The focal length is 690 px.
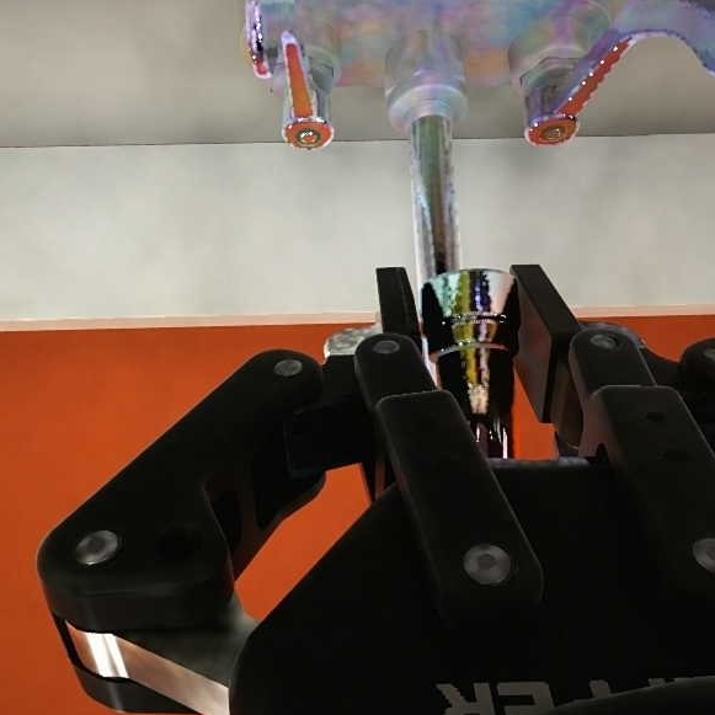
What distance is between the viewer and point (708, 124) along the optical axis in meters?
0.388

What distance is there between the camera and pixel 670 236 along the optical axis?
37.3 cm

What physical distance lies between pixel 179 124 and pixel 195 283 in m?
0.086

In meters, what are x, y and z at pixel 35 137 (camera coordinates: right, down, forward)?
(-0.172, -0.118, 0.366)

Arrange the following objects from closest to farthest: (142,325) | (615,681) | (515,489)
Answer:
(615,681) < (515,489) < (142,325)

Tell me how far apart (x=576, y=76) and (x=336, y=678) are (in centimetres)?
24.5

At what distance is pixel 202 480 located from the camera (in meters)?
0.095

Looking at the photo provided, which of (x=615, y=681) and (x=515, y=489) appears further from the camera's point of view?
(x=515, y=489)

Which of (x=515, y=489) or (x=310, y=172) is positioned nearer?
(x=515, y=489)

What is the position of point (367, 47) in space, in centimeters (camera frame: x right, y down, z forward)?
(0.4, -12.7, 28.8)

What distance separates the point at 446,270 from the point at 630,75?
0.572ft

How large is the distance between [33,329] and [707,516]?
0.345m

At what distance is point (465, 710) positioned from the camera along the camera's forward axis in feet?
0.222

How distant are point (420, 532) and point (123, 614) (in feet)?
0.121

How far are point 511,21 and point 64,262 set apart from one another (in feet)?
0.786

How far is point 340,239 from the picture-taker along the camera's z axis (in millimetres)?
364

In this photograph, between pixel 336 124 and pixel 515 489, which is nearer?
pixel 515 489

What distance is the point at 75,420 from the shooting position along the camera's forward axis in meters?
0.342

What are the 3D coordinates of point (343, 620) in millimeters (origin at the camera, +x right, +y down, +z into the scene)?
(-2, 30, 77)

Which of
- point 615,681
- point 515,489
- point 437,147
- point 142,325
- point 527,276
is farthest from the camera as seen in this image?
point 142,325

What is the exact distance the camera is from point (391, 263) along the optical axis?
361mm

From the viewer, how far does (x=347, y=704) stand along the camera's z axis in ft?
0.225

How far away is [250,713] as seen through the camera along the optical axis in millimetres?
69
